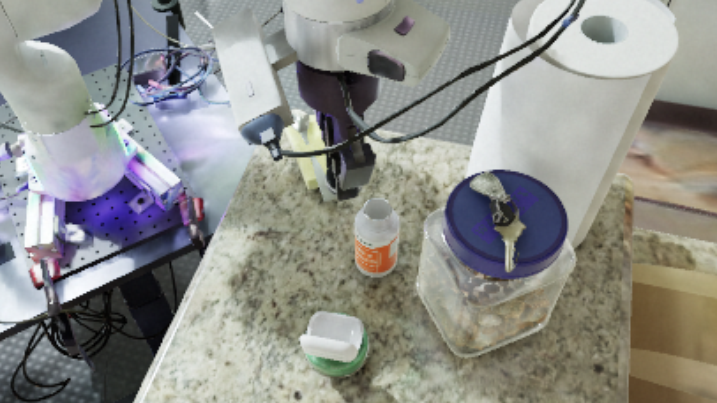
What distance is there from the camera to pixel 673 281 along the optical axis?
90.2 centimetres

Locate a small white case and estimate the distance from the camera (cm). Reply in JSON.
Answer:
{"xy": [341, 343], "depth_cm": 66.5}

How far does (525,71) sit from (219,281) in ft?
1.375

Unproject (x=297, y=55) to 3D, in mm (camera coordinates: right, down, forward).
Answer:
(-51, -117, 535)

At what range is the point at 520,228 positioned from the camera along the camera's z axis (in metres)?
0.614

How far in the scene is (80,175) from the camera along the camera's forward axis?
40.56 inches

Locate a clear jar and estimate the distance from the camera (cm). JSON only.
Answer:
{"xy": [486, 301], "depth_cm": 62.8}

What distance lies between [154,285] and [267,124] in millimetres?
855

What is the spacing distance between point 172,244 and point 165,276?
0.868m

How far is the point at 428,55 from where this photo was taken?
0.509 meters

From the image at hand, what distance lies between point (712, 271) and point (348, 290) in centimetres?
51.2

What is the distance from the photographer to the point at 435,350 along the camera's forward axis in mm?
738

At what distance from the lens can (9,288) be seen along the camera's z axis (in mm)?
1041

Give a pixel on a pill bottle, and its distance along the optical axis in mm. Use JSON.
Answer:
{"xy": [369, 230], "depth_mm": 730}

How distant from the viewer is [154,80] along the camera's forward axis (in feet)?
4.374

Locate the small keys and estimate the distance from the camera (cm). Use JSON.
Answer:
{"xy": [504, 225], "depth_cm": 61.9}

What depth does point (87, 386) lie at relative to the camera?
1.705 meters

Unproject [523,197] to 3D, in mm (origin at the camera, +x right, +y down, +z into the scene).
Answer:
(156, -4, 650)
